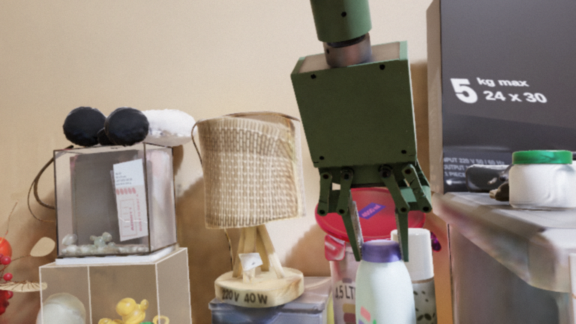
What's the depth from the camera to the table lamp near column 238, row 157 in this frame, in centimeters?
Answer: Approximately 57.0 centimetres
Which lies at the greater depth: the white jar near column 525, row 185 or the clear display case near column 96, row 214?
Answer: The clear display case
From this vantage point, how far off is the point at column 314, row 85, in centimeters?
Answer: Approximately 33.7 centimetres
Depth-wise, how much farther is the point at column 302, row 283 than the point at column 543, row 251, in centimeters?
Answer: Approximately 38.1 centimetres
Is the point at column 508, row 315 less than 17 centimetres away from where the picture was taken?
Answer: No
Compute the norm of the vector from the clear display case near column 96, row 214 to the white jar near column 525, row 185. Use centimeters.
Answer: Approximately 57.7 centimetres
